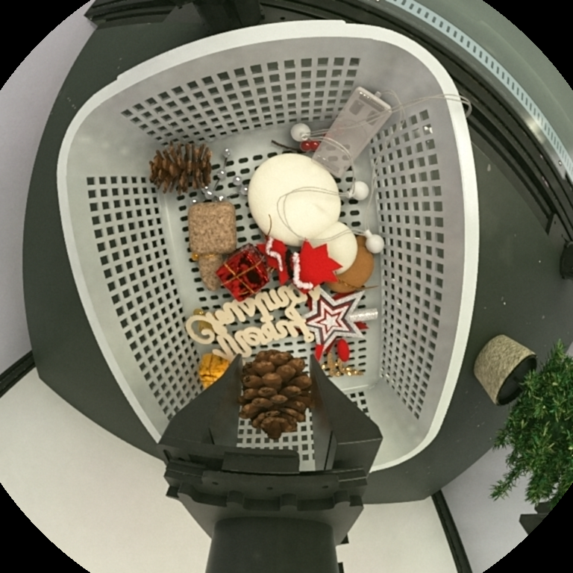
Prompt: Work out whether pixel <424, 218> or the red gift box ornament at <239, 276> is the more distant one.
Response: It's the red gift box ornament at <239, 276>.

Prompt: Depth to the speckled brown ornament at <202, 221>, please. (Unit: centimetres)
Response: About 19.1 centimetres from the camera.

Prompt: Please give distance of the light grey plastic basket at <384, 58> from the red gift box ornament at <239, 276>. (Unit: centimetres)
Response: I'd say 19.2 centimetres.

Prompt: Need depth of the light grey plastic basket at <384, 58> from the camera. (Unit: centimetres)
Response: Looks like 9.0 centimetres.

